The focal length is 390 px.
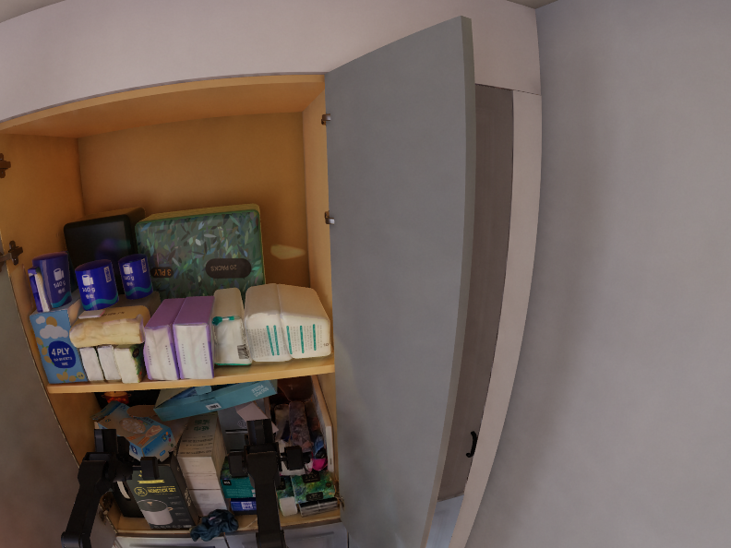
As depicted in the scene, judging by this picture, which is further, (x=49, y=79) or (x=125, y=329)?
(x=125, y=329)

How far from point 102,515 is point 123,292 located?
0.748 metres

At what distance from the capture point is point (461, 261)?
481 mm

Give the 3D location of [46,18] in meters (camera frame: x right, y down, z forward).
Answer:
(-0.673, -0.575, 0.505)

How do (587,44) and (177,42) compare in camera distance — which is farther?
(587,44)

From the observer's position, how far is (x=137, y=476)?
2.945 ft

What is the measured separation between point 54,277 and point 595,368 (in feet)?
4.374

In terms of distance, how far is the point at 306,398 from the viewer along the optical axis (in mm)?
1443

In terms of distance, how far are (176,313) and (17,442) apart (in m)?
0.549

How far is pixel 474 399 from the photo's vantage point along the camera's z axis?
1.092m

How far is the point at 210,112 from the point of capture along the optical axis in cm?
103.7

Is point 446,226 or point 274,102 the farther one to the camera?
point 274,102

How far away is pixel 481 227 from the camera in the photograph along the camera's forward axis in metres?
0.929

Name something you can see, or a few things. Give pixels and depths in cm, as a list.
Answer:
- blue paper roll (99,283): 82.3 cm
- blue tissue pack (58,342): 75.5 cm
- purple white pack (158,349): 81.3 cm

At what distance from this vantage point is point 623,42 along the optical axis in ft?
1.915

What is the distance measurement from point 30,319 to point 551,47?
1.488 metres

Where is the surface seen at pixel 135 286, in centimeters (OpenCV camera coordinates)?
(-64.8, 3.0, 95.8)

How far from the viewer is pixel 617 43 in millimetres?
598
